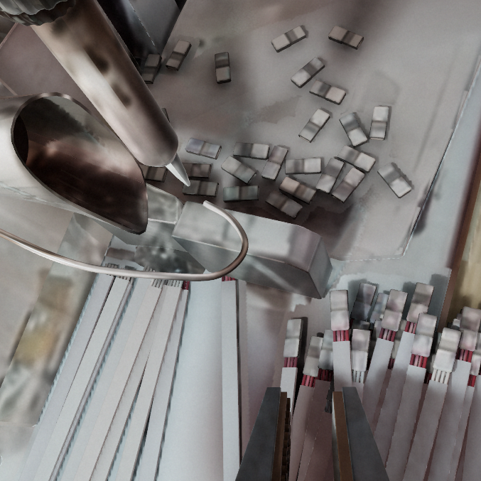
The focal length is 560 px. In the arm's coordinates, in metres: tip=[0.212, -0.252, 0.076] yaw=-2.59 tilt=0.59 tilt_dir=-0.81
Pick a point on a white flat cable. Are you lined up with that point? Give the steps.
White flat cable: at (229, 436)
Spot straight below the gripper: (321, 426)
Gap right in the picture ≈ -0.036 m
Gap up in the picture ≈ -0.004 m
Picture right, in the arm's axes = (cos(yaw), sin(yaw)) = (cos(-2.59), sin(-2.59)) = (-0.852, -0.524)
Picture up, in the arm's axes = (-sin(yaw), cos(yaw)) = (0.524, -0.852)
Move = gap right × picture right + gap up × picture up = -0.036 × (-0.852, -0.524) + (-0.004) × (0.524, -0.852) = (0.029, 0.022) m
New position = tip + move = (0.212, -0.252) + (0.029, 0.022) = (0.241, -0.230) m
Distance to move = √(0.029² + 0.022²) = 0.036 m
Lined up (within 0.02 m)? 0.036 ≥ 0.02, so no
